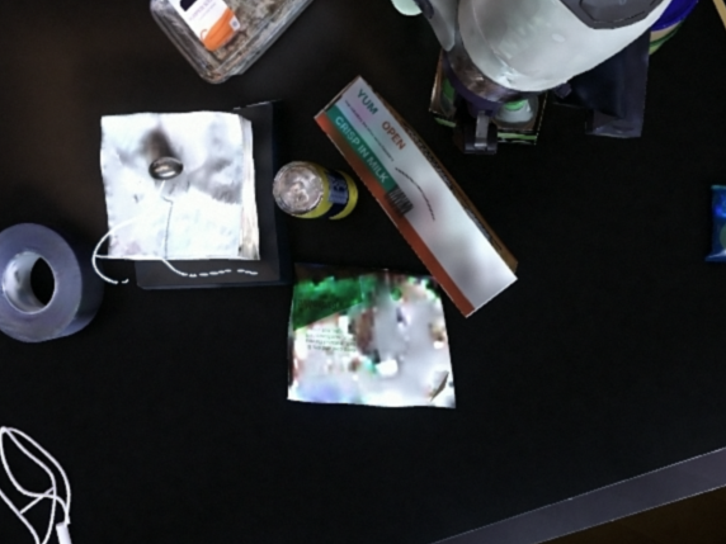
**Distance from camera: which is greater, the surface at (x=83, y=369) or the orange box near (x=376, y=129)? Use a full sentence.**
Out of the surface at (x=83, y=369) and the orange box near (x=376, y=129), the one further from the camera is the surface at (x=83, y=369).

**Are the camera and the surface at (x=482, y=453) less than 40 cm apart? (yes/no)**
No.

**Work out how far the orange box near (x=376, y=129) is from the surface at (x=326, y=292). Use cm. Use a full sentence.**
The actual distance between the orange box near (x=376, y=129) and the surface at (x=326, y=292) is close to 32.9 cm.

